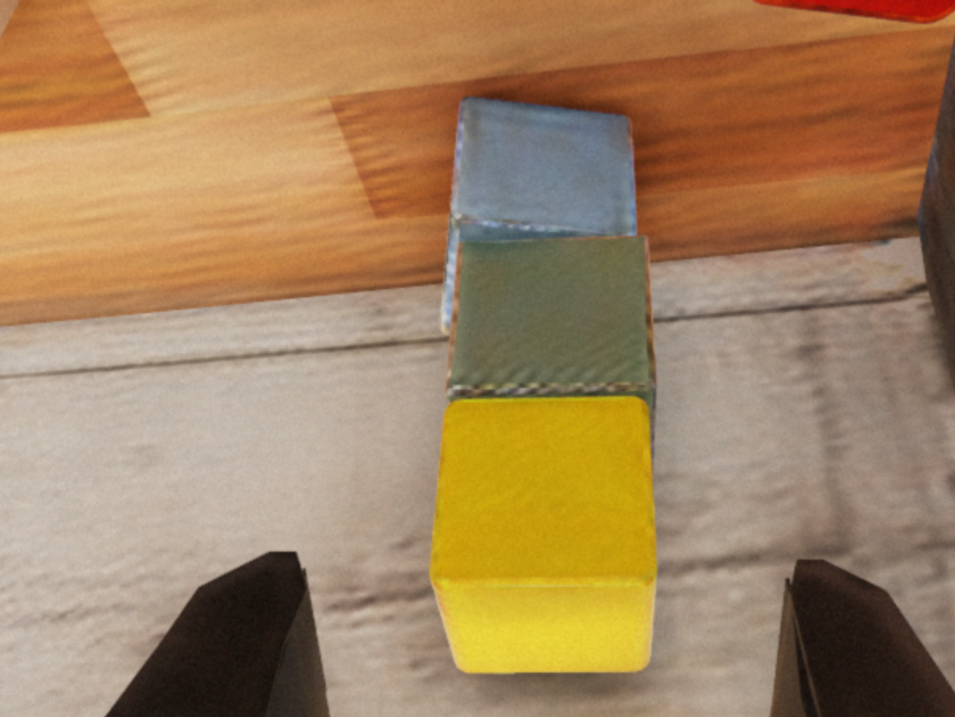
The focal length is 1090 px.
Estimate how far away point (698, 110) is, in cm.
18.7
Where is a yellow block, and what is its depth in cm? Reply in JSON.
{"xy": [566, 492], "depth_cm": 14.3}
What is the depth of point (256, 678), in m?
0.105
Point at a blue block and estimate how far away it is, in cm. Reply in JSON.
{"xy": [534, 194], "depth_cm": 17.2}
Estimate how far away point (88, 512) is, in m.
0.203
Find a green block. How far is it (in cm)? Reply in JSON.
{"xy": [507, 288], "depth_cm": 16.3}
